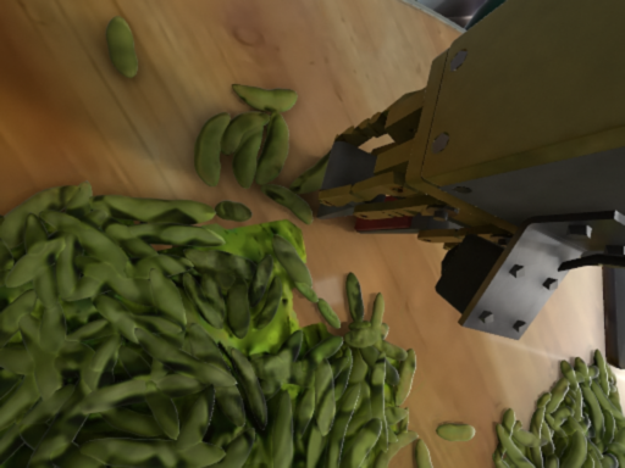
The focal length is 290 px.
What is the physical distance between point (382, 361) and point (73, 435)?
0.170m

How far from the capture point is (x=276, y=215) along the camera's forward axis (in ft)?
0.634

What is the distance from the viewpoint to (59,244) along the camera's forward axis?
0.450 ft

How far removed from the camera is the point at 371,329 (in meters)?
0.207

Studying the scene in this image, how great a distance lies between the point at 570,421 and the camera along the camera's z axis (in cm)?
29.7

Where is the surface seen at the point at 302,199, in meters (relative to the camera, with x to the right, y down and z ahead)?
(-0.007, -0.023, 0.195)

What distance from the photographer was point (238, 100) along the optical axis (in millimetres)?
186

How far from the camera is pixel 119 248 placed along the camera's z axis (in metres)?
0.148

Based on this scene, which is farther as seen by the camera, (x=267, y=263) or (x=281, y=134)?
(x=281, y=134)

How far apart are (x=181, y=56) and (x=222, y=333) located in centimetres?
16.4

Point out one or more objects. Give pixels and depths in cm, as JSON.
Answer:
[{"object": "loose edamame pod", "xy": [215, 124], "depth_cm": 17.2}]

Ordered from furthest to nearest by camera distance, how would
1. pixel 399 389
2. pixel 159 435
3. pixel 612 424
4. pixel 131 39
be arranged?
1. pixel 612 424
2. pixel 399 389
3. pixel 131 39
4. pixel 159 435

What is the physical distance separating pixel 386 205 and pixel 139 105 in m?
0.149

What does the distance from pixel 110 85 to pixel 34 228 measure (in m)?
0.084

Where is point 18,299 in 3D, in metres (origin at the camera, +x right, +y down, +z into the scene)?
(-0.137, 0.030, 0.135)

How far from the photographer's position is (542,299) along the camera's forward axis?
0.091 meters

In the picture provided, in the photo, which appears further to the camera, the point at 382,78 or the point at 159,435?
the point at 382,78

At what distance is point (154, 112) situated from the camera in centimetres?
16.7
